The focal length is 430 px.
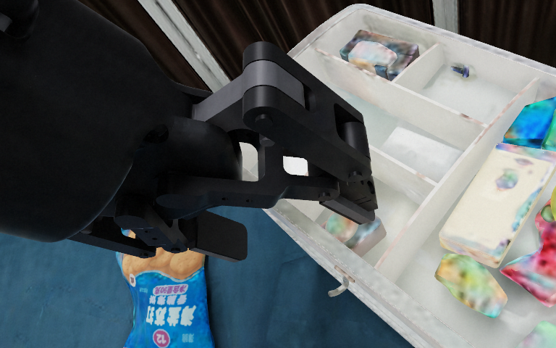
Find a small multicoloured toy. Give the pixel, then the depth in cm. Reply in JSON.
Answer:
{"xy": [486, 292], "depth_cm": 17.6}

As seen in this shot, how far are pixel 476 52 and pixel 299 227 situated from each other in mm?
136

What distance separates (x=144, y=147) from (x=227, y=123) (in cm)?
2.7

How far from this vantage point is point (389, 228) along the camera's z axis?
22.6cm

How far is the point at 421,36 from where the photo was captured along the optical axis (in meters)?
0.25

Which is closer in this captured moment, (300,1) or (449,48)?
(449,48)

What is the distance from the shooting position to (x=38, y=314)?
0.55 m

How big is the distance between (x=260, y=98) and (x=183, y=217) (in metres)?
0.09

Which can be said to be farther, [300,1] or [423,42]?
[300,1]

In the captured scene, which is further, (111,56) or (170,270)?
(170,270)

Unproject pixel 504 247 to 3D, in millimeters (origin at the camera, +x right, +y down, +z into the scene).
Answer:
(98, 32, 185)

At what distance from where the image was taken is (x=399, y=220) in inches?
8.88

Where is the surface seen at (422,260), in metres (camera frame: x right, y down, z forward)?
(0.072, 0.043, 0.212)

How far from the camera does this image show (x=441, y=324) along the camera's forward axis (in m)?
0.16

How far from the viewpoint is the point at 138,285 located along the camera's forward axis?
0.47m

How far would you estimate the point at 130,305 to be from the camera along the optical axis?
19.95 inches

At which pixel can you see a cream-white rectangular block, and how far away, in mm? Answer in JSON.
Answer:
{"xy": [522, 173], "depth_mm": 196}

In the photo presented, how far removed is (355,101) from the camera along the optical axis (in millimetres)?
269

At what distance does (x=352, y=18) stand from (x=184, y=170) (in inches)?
6.91
